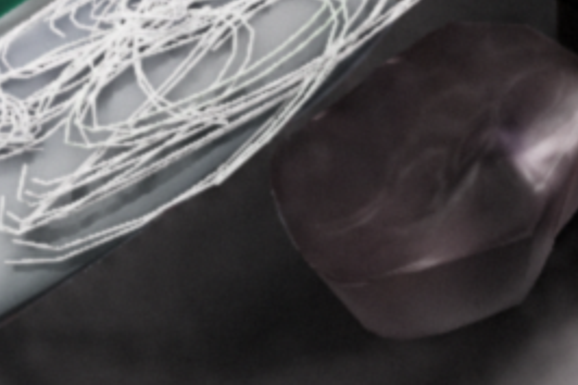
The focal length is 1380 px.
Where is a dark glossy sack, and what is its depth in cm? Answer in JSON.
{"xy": [485, 131], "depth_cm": 213.2}
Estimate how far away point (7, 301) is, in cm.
149.7
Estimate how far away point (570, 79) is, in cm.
223.8
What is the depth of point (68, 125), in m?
1.539
